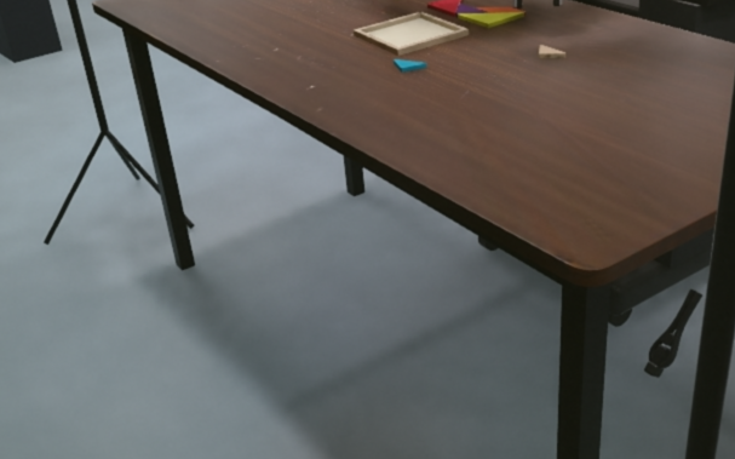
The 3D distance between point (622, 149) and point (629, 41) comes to 43cm.
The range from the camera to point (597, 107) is 133cm.
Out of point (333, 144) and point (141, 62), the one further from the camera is point (141, 62).
